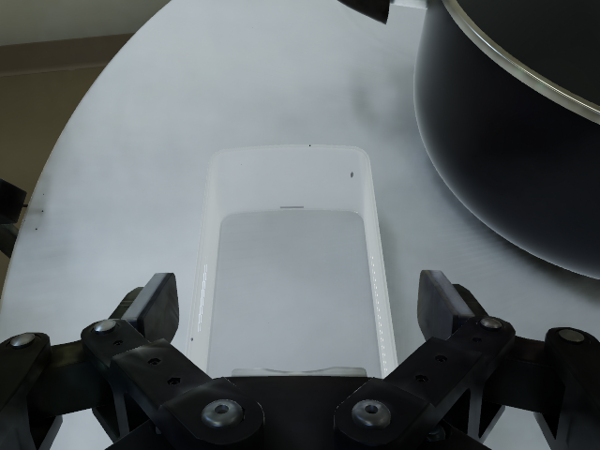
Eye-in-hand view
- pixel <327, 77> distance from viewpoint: 35.1 centimetres.
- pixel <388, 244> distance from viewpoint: 26.7 centimetres.
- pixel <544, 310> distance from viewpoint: 24.3 centimetres.
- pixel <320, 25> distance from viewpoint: 38.9 centimetres.
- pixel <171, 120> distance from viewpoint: 32.7 centimetres.
